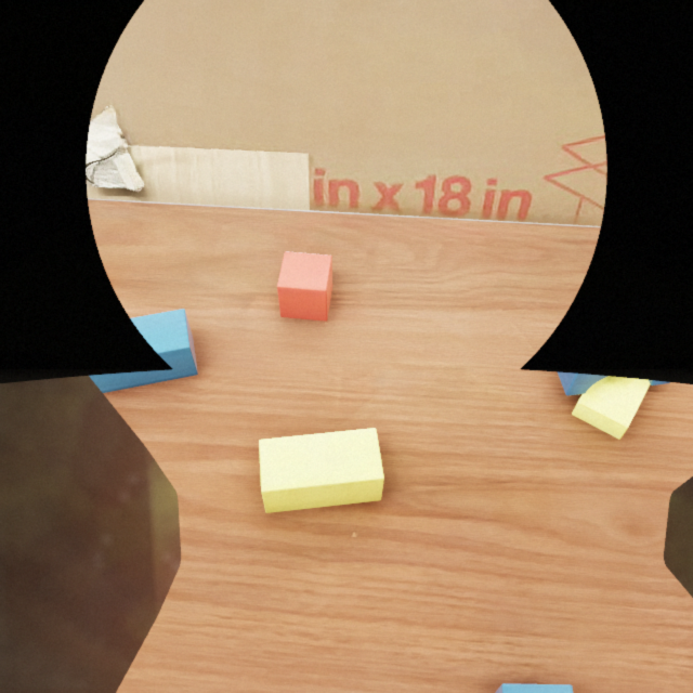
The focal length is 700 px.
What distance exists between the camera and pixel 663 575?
1.118 feet

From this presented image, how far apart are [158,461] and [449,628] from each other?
0.17m

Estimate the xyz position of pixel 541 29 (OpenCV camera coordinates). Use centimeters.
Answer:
(12.0, -19.4, 42.7)

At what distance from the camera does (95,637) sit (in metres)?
0.07

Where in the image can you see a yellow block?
(300, 476)

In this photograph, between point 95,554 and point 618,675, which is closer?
point 95,554

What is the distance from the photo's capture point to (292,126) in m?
0.48

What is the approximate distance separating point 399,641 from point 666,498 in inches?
6.29

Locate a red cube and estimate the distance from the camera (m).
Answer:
[298, 293], 0.413 m

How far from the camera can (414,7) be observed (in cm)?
42.4

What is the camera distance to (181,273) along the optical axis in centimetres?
45.6

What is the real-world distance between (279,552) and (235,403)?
9.2cm

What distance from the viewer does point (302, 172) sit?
49.9cm

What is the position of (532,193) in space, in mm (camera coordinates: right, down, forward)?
(132, -109, 497)

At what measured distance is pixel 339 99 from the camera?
1.523ft

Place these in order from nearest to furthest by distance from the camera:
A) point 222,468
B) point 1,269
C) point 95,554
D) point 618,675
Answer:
point 1,269
point 95,554
point 618,675
point 222,468

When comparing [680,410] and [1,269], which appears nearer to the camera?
[1,269]

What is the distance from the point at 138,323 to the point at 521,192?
0.28 meters

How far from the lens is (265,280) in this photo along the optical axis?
17.80 inches
